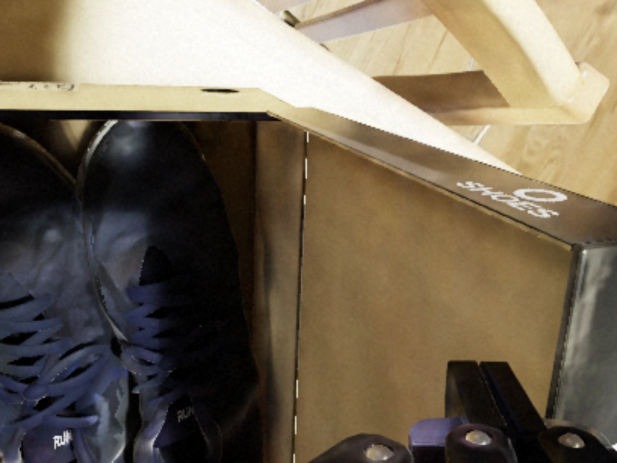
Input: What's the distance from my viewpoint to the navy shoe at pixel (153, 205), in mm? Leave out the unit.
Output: 406
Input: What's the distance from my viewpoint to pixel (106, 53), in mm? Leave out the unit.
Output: 427
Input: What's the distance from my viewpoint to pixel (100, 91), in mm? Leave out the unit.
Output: 391
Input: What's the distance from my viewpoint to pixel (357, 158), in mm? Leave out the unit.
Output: 301
